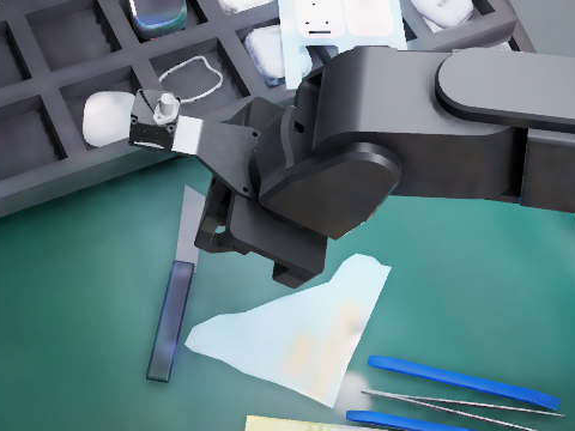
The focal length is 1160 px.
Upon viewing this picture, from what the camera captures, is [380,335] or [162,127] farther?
[380,335]

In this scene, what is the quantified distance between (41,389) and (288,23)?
1.087 feet

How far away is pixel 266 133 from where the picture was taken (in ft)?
2.15

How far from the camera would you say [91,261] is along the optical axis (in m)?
0.81

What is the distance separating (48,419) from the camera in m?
0.74

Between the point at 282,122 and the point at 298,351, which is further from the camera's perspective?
the point at 298,351

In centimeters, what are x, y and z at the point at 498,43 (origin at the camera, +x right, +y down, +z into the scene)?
(16.7, -13.6, 92.0)

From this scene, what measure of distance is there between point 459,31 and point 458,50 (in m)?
0.30

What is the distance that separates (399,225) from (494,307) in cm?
9.0

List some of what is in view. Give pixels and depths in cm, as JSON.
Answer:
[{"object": "light blue scrap", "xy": [308, 351], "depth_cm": 78.1}, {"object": "dark blue knife", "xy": [171, 320], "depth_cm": 78.2}, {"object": "long blue strip", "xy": [518, 392], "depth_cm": 77.3}, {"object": "metal tweezers", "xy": [399, 398], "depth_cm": 76.4}]

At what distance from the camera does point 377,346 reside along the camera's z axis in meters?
0.79

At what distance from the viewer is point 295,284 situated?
2.267 ft

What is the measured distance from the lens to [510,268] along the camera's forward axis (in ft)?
2.73

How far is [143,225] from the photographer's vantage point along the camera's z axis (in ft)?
2.71

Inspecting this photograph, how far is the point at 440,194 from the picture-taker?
2.069 ft

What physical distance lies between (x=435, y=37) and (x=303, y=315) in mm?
246

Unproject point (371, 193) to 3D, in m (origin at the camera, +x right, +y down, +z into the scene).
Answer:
(0.045, -0.012, 0.621)

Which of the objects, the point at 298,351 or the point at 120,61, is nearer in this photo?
the point at 298,351
